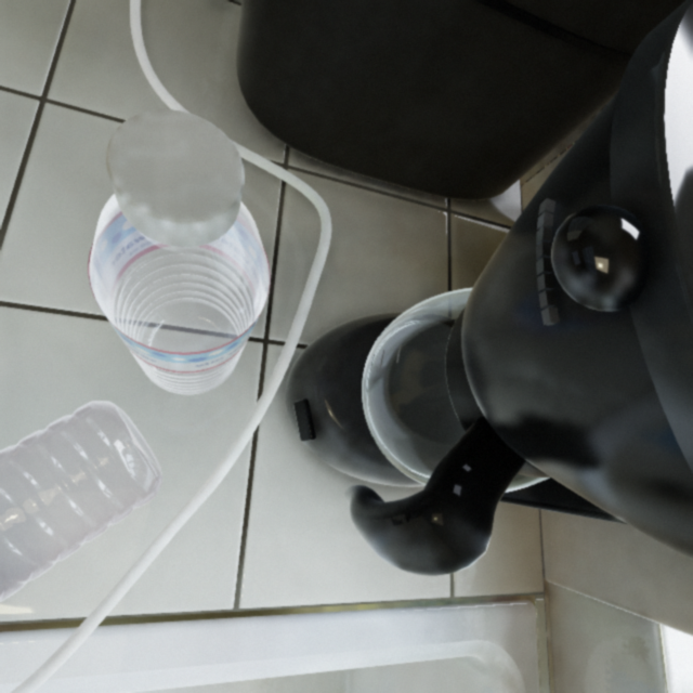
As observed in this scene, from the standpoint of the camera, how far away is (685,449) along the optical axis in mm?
70

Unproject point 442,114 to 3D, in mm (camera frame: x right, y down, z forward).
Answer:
(63, -153, 273)

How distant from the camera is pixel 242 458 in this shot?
273 mm

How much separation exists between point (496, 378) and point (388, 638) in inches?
9.44

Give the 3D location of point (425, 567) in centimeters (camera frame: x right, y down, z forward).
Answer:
(2.8, 7.8, 14.6)

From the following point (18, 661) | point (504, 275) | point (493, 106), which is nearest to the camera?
point (504, 275)

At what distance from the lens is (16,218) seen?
0.261 m

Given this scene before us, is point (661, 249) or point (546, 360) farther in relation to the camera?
point (546, 360)

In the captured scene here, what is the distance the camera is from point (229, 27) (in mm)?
346

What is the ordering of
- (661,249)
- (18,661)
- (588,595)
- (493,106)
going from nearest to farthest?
(661,249) → (18,661) → (493,106) → (588,595)

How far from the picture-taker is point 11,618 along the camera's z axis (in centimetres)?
21.7

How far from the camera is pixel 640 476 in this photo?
84 mm

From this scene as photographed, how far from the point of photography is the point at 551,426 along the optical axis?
0.104 metres

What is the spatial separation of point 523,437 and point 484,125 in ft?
0.787

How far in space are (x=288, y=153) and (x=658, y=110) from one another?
0.307 meters

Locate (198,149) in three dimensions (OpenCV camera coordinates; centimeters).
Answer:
(-3.5, -4.7, 9.8)

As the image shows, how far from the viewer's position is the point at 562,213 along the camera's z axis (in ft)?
0.310

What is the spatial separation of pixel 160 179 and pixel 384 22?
7.66 inches

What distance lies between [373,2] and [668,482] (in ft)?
0.809

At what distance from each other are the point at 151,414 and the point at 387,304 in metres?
0.189

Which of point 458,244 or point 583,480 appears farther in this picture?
point 458,244

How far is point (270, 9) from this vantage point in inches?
9.44
